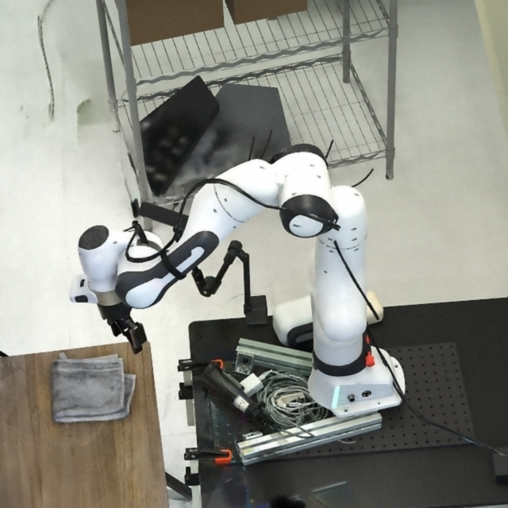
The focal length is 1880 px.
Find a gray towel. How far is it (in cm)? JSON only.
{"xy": [113, 390], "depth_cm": 445.7}
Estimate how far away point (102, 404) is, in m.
4.425
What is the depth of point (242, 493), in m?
4.264
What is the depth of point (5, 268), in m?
5.697
